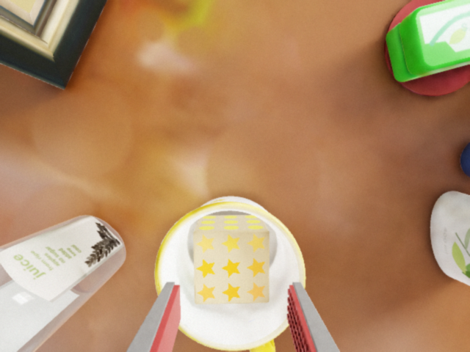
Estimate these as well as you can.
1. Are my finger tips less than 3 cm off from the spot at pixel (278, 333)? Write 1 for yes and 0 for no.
0
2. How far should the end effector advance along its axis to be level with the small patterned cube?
About 5.0 cm
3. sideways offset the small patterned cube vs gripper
1.2 cm to the left
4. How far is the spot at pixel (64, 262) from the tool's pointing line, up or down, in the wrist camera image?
0.8 cm up
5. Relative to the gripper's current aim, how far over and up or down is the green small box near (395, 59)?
14.3 cm to the right, 15.4 cm up
